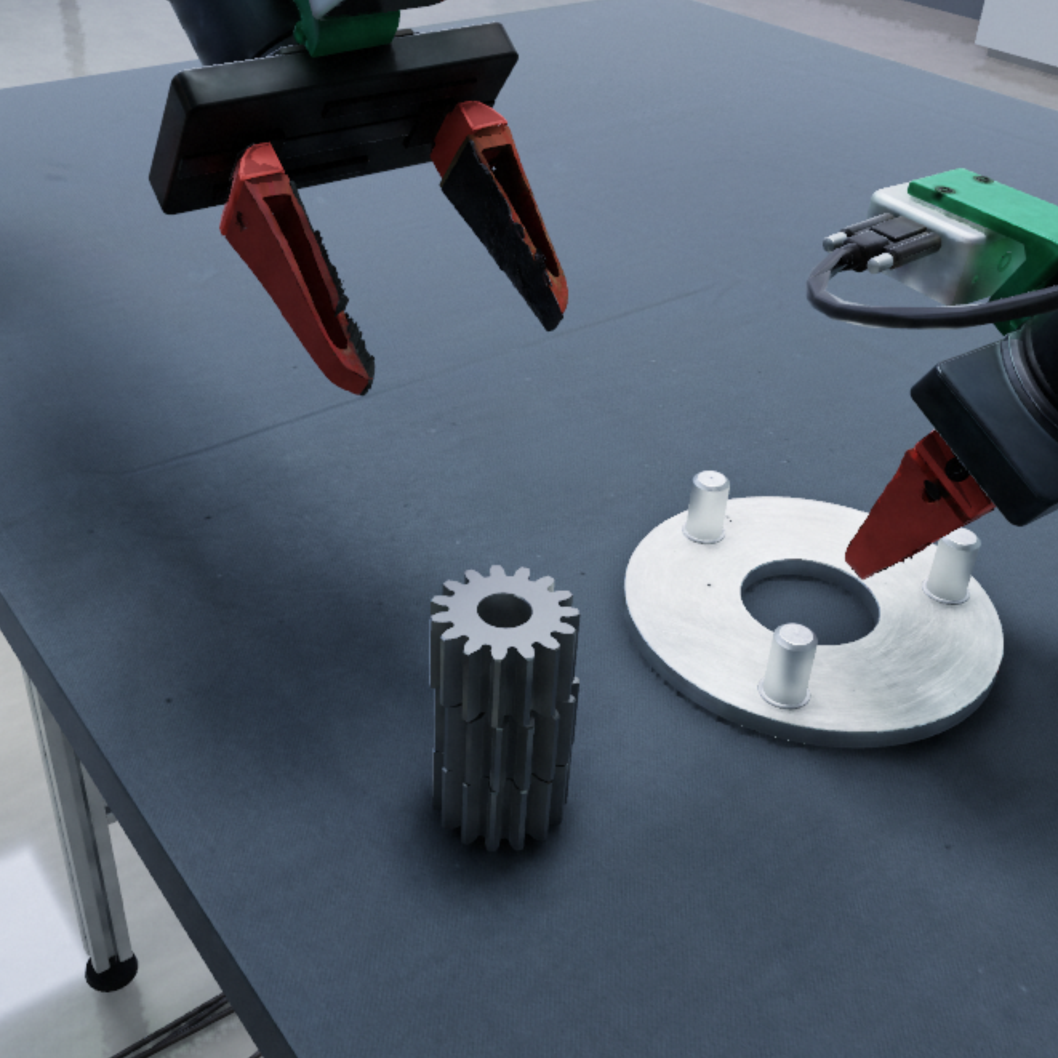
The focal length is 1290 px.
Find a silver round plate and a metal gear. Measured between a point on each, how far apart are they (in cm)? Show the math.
Silver round plate: at (847, 695), depth ≈ 43.7 cm
Metal gear: at (546, 807), depth ≈ 38.3 cm
Offset across the image ≈ 10.8 cm
Depth offset = 43.7 − 38.3 = 5.4 cm
Straight-line distance = √(offset across the image² + depth offset²) = √(10.8² + 5.4²) = 12.1 cm
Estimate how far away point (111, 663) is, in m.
0.453
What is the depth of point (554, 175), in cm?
86.9
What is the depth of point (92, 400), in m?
0.605
